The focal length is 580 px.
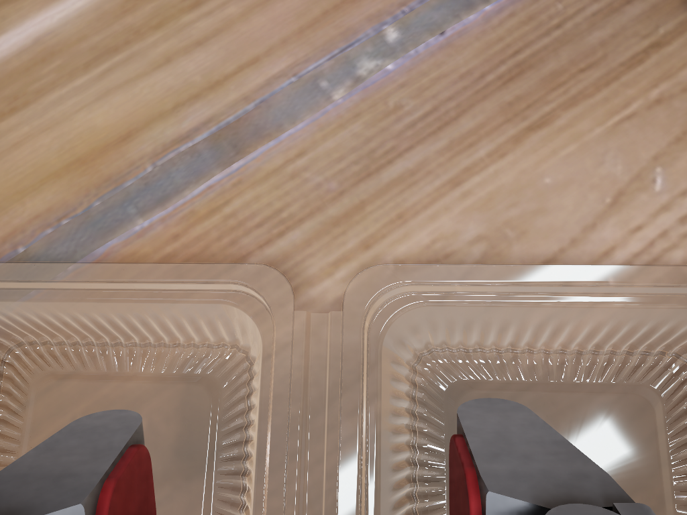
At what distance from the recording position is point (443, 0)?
23.4 cm

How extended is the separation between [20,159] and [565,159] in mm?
213

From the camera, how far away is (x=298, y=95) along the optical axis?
9.00 inches

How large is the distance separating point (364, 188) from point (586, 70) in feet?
0.318

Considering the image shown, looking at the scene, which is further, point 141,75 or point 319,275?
point 141,75

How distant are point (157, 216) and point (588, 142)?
0.541ft

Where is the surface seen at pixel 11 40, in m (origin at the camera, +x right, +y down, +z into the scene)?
(-0.143, -0.093, 0.247)

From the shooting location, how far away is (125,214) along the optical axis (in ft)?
0.728

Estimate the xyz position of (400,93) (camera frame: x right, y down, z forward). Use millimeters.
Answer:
(22, -64, 225)

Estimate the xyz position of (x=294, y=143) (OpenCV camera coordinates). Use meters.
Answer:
(-0.019, -0.044, 0.224)

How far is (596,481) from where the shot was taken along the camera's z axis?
4.53 inches

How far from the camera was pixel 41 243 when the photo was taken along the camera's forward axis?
22.2 cm

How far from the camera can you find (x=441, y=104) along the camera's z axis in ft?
0.730

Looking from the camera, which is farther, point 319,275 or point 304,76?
point 304,76

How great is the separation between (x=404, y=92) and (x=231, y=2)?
0.277 feet

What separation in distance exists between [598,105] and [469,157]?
5.2cm

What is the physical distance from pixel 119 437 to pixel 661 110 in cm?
21.3

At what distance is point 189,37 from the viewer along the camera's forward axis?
0.787 feet

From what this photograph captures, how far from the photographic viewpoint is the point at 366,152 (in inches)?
8.67

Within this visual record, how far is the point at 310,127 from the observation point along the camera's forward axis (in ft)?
0.737

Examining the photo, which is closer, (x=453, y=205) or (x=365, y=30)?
(x=453, y=205)
